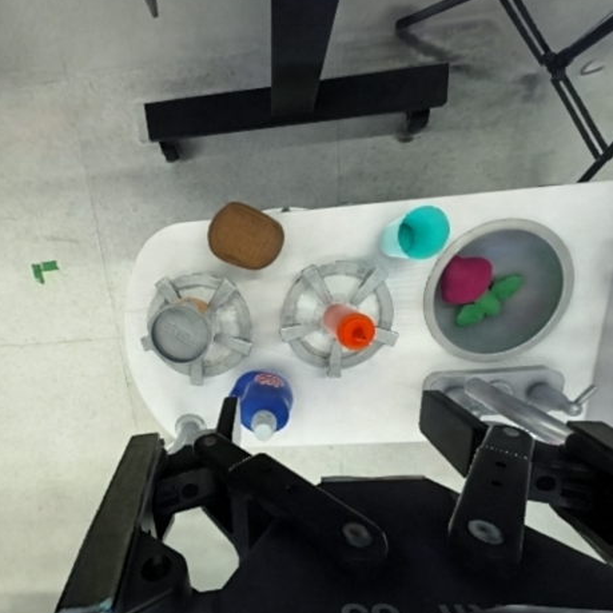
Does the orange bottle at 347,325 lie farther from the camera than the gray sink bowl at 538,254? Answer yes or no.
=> No.
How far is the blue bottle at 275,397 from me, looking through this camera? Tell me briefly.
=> 32.3 centimetres.
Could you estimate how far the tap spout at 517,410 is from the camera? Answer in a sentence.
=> It's 29.1 centimetres away.
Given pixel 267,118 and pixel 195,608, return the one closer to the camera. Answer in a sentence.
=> The closer one is pixel 195,608.
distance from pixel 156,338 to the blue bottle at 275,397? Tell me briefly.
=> Roughly 14.2 centimetres in a straight line.
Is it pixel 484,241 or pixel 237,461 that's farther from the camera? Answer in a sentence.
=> The farther one is pixel 484,241.
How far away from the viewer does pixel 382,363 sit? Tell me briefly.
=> About 42.5 centimetres from the camera.
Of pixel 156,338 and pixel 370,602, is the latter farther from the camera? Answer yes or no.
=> No.
